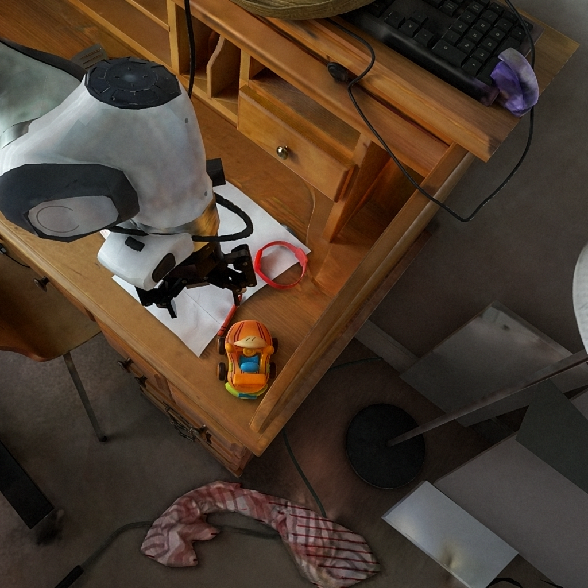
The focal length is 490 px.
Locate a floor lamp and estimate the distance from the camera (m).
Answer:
[390,461], 1.465 m

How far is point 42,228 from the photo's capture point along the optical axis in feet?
1.340

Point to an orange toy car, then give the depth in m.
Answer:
[243, 355], 0.779 m

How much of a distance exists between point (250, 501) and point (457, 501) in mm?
620

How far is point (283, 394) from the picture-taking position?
2.066ft

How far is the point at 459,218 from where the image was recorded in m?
0.516

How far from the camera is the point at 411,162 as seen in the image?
1.835ft

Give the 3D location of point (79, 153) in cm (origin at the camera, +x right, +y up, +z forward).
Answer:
(-16.7, 11.0, 38.0)

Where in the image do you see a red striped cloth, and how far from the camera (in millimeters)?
[317,561], 1321 millimeters

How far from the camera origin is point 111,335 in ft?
2.783

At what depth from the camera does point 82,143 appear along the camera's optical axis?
1.235 ft

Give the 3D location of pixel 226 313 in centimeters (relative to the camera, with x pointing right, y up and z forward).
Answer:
(-11.5, -3.3, 83.3)

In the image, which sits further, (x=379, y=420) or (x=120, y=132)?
(x=379, y=420)

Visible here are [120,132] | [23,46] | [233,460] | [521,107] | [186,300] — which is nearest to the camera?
[120,132]

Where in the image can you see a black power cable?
[190, 31]

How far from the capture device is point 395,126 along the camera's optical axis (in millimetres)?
558

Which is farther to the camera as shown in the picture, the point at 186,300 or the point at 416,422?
the point at 416,422

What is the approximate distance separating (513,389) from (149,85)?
762 mm

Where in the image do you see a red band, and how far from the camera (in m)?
[298, 255], 0.865 m

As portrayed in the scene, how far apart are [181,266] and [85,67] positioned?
701 millimetres

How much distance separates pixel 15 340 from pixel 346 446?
3.076ft

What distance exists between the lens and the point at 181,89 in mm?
392
